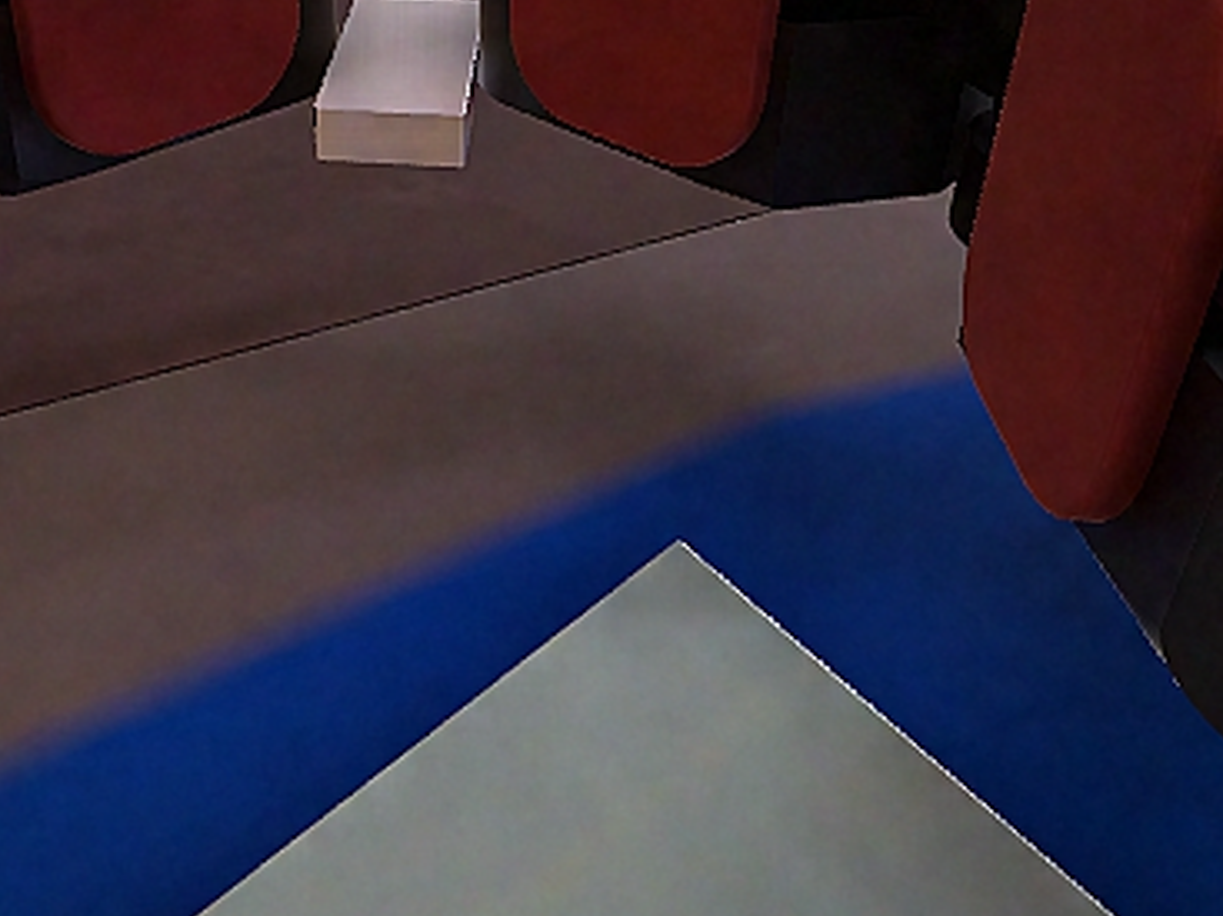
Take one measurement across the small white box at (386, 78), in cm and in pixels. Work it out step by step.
Real size ≈ 1.6 cm
Endpoints: (327, 76), (479, 83)
Apparent size = √((479 - 327)² + (83 - 76)²) = 152 px
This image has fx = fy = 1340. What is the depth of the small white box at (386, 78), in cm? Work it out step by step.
Depth = focal length · real size / apparent size = 1340 · 1.6 / 152 = 14.1 cm
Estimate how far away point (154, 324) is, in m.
0.171
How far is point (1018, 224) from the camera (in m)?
0.086
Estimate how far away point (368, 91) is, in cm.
13.4
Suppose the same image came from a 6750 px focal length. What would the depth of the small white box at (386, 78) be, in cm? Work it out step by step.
Depth = focal length · real size / apparent size = 6750 · 1.6 / 152 = 71.1 cm
